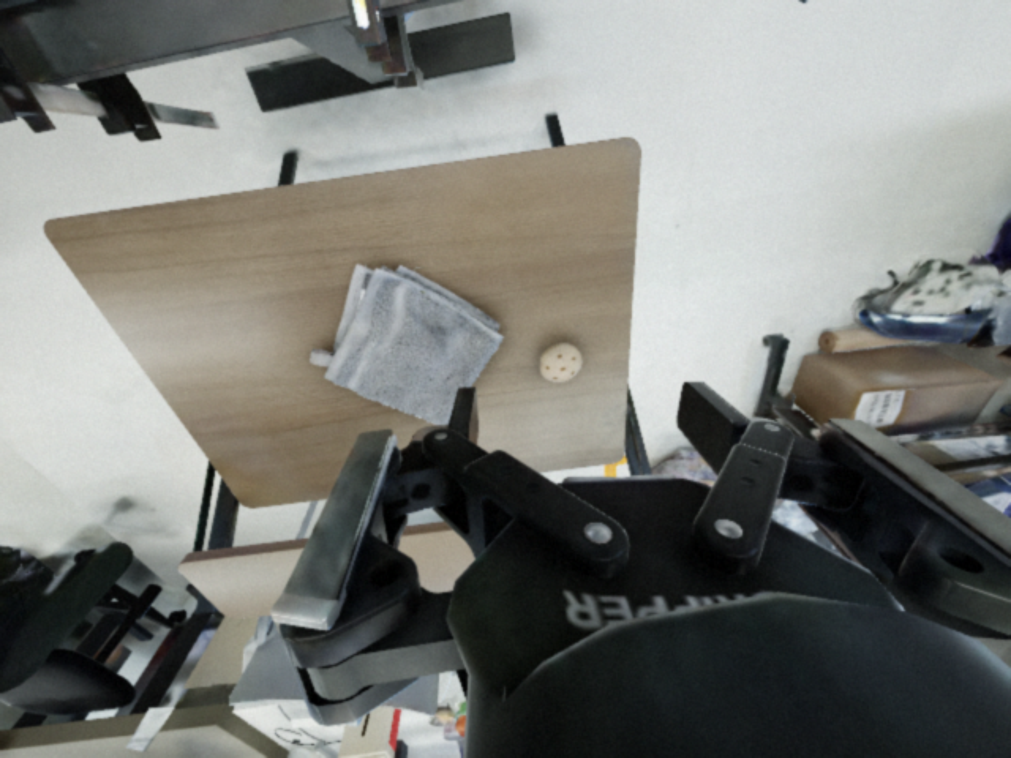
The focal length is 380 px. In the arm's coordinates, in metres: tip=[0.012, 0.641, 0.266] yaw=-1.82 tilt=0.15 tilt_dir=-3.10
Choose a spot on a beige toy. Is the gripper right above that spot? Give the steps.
Beige toy: pixel (553, 363)
Spot straight below the gripper: (519, 246)
Offset right in the image ≈ 0.039 m
Offset up in the image ≈ -0.136 m
Image right, in the arm's axes = (cos(yaw), sin(yaw)) = (cos(-1.82), sin(-1.82)) = (-0.247, -0.969)
Image up, in the arm's axes = (-sin(yaw), cos(yaw)) = (0.969, -0.247)
Move = offset right × image right + offset up × image up = 0.039 × (-0.247, -0.969) + (-0.136) × (0.969, -0.247) = (-0.141, -0.004) m
New position = tip + move = (0.012, 0.641) + (-0.141, -0.004) = (-0.129, 0.637) m
Length of the move = √((-0.141)² + (-0.004)²) = 0.141 m
Lined up (within 0.02 m)? 0.141 ≥ 0.02, so no
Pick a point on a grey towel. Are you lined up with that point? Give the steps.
Grey towel: pixel (441, 340)
Spot straight below the gripper: (519, 246)
Offset right in the image ≈ -0.099 m
Offset up in the image ≈ -0.103 m
Image right, in the arm's axes = (cos(yaw), sin(yaw)) = (cos(-1.82), sin(-1.82)) = (-0.247, -0.969)
Image up, in the arm's axes = (-sin(yaw), cos(yaw)) = (0.969, -0.247)
Move = offset right × image right + offset up × image up = -0.099 × (-0.247, -0.969) + (-0.103) × (0.969, -0.247) = (-0.075, 0.121) m
New position = tip + move = (0.012, 0.641) + (-0.075, 0.121) = (-0.063, 0.762) m
Length of the move = √((-0.075)² + 0.121²) = 0.142 m
Lined up (within 0.02 m)? 0.142 ≥ 0.02, so no
